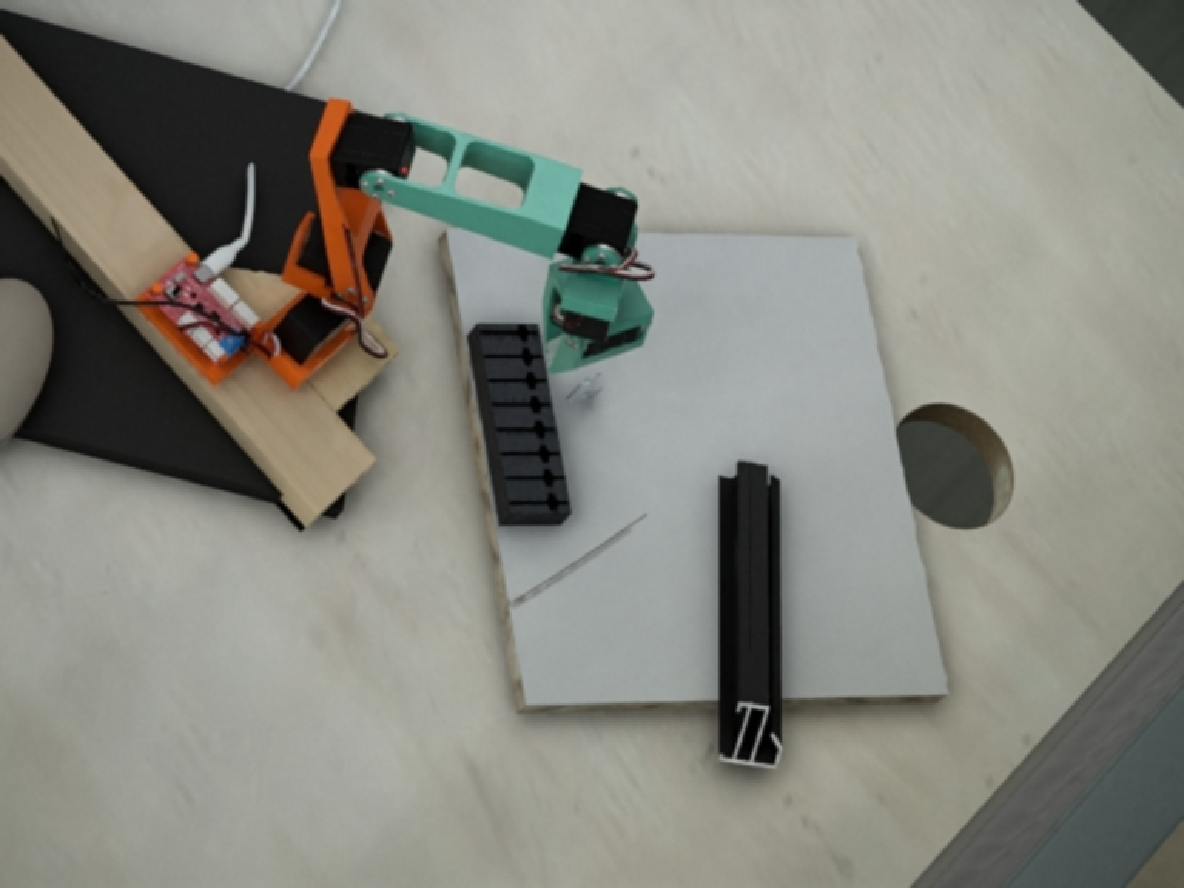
Prompt: The black slotted holder seen at 512,393 — real length?
Response: Approx. 0.4 ft

Prompt: The black profile seen at 756,696, length end to end?
Response: Approx. 0.6 ft

Prompt: Determine the physical width of the black profile seen at 756,696.
Response: Approx. 0.1 ft

Prompt: Please determine how far apart the black profile seen at 756,696 and the black slotted holder seen at 512,393 are.
Response: Approx. 0.7 ft

